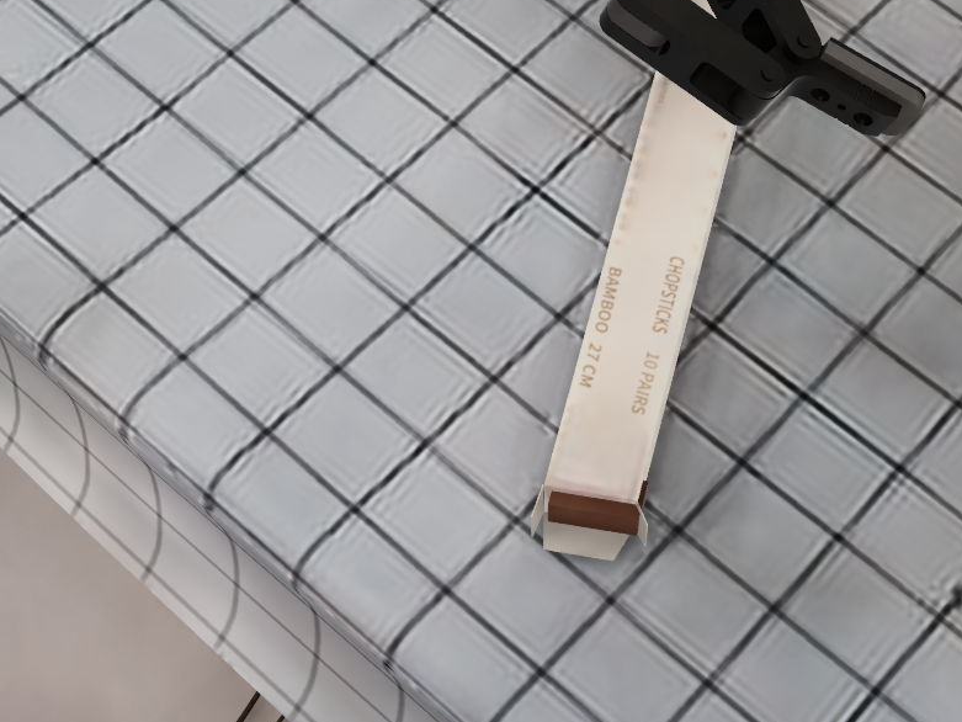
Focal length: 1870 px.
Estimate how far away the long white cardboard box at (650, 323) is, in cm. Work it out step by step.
Physical size ~ 3.7 cm
Opposite edges: (592, 308), (683, 333)
Apparent size = sqrt((683 - 592)**2 + (333 - 308)**2) = 94 px
Distance = focal length * physical size / apparent size = 1870 * 3.7 / 94 = 73.6 cm
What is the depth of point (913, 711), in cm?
67.7
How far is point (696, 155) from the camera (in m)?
0.753
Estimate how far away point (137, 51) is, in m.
0.806
